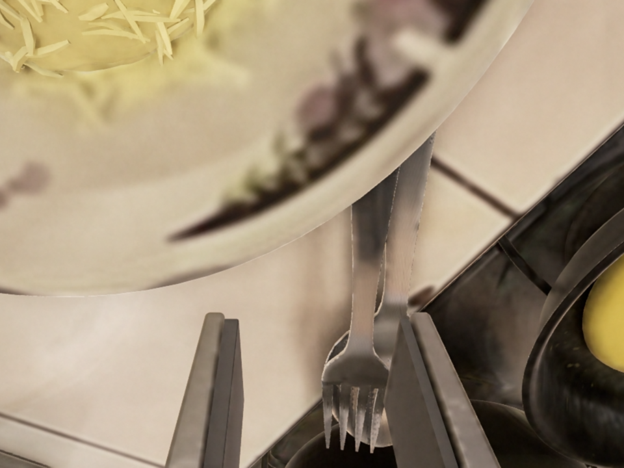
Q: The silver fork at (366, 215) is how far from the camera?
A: The depth is 13.3 cm.
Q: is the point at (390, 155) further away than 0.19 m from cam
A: No
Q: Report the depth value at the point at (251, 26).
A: I'd say 10.5 cm.
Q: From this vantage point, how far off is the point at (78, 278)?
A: I'd estimate 11.8 cm.
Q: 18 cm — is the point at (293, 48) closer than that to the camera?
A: Yes
